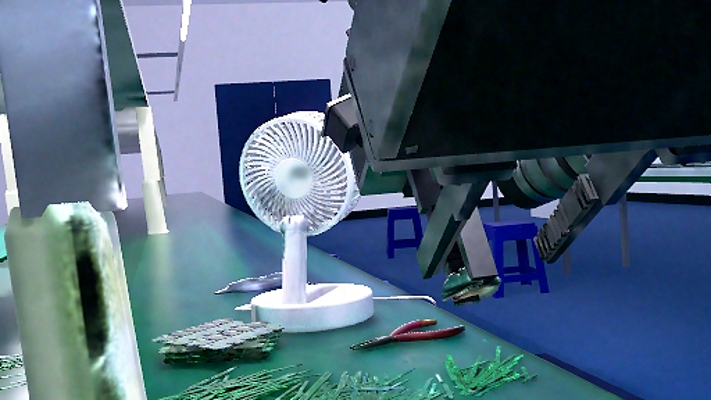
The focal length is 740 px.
Which of these two is further from the camera: the spot at pixel 554,29, the white desk fan @ 292,182? Tell me briefly.
=> I think the white desk fan @ 292,182.
Compute the depth of the spot at pixel 443,363 in camera coordinates. Tell me briefly.
=> Somewhere near 26.7 inches.
Camera-wise, the spot at pixel 482,22 or the spot at pixel 29,170, which is closer? Tell me briefly.
=> The spot at pixel 482,22 is closest.
Camera-to-spot at pixel 270,259 range? Tell me briefly.
=> It's 62.6 inches away.
Tell me how far into the scene the spot at pixel 228,253 sits, measured from the camera. Tell me briefly.
=> About 69.2 inches from the camera.
The spot at pixel 171,292: less than 30 inches from camera?
=> No.
need distance the white desk fan @ 292,182 to the spot at pixel 228,253
Tell me briefly.
=> It's about 35.5 inches.
